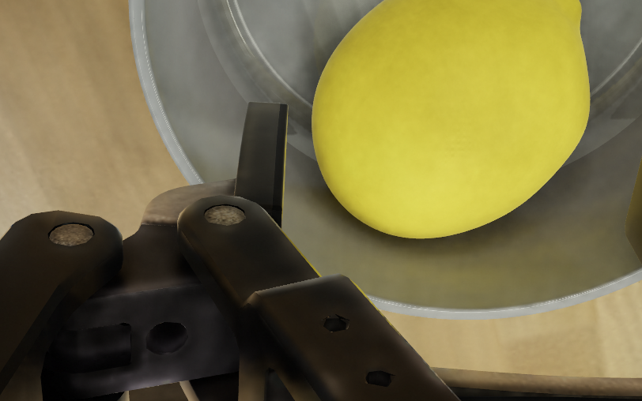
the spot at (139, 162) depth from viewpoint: 24.5 centimetres
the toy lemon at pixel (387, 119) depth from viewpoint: 18.3 centimetres
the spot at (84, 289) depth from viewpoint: 10.8 centimetres
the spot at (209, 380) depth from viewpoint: 12.6 centimetres
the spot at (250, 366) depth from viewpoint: 10.2 centimetres
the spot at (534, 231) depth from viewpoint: 21.1 centimetres
